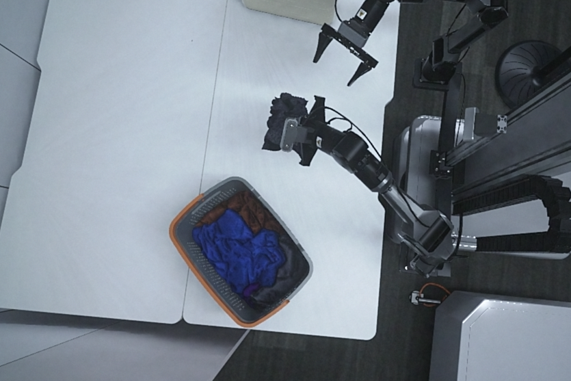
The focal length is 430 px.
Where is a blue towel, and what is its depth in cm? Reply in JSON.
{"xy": [252, 254], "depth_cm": 130.7}
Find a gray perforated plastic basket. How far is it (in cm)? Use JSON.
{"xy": [223, 296], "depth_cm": 117.4}
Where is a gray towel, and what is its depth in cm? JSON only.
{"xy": [262, 300], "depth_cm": 128.9}
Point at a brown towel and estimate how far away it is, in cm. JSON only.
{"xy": [252, 208], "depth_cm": 132.0}
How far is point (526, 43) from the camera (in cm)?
227.3
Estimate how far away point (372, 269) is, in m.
1.352
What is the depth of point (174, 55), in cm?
144.2
